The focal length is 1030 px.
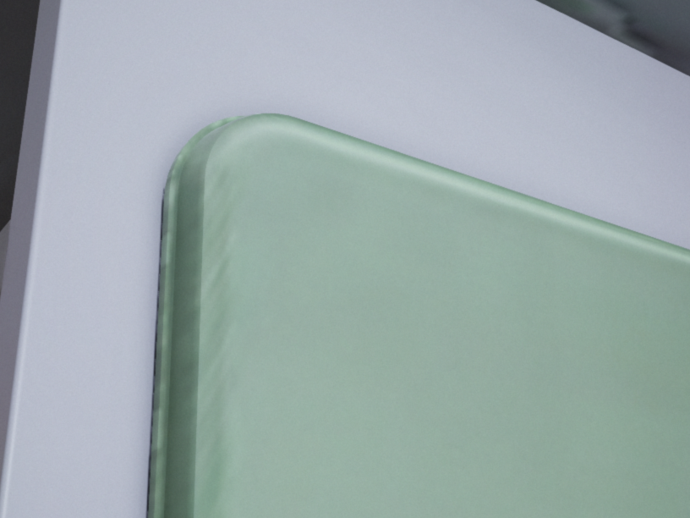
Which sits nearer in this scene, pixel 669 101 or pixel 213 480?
pixel 213 480

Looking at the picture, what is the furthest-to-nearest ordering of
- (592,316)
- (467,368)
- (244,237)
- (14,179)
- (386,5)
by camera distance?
(14,179) → (386,5) → (592,316) → (467,368) → (244,237)

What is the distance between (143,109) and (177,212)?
3.6 centimetres

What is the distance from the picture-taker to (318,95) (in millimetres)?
343

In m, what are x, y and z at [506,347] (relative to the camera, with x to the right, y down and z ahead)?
(0.051, 0.028, 0.325)

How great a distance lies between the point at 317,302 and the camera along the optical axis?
288 millimetres

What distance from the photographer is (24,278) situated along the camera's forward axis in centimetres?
26.5

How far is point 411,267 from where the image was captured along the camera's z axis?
0.313m

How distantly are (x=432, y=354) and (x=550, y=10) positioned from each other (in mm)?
199

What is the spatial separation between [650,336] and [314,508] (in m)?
0.162

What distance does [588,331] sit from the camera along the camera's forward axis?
35.0cm

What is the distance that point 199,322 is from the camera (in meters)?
0.265

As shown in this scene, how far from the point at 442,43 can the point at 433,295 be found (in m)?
0.120

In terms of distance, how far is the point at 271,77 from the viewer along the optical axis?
0.334 meters

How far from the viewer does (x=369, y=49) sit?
1.200ft

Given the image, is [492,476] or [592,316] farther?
[592,316]

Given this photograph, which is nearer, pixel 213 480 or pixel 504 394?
pixel 213 480

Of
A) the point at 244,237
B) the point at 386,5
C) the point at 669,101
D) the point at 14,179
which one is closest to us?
the point at 244,237

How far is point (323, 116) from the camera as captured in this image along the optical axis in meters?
0.341

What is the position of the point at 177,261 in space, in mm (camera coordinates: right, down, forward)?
(-45, 1, 279)

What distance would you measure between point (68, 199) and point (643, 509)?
0.205 m

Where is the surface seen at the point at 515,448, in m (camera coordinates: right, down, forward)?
(0.052, 0.057, 0.311)

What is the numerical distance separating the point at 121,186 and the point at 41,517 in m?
0.092
